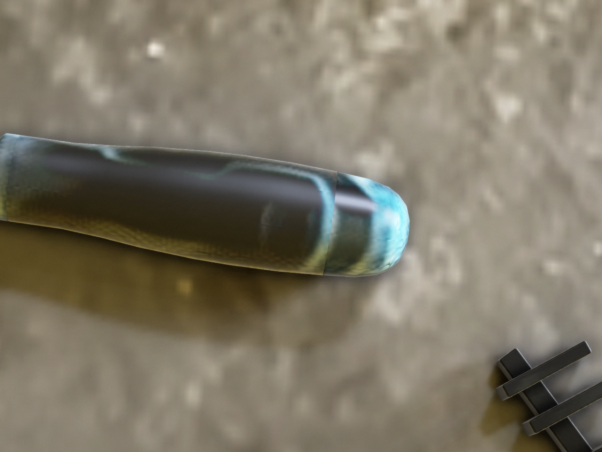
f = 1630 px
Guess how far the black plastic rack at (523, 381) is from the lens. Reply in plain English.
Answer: In this image, the depth of the black plastic rack at (523, 381) is roughly 45.1 cm.
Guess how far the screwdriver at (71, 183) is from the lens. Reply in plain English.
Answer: In this image, the depth of the screwdriver at (71, 183) is roughly 43.9 cm.
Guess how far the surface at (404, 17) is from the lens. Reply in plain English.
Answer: In this image, the depth of the surface at (404, 17) is roughly 48.1 cm.
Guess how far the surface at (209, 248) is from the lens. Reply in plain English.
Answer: In this image, the depth of the surface at (209, 248) is roughly 44.2 cm.
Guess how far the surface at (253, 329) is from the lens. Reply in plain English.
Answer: In this image, the depth of the surface at (253, 329) is roughly 46.0 cm.
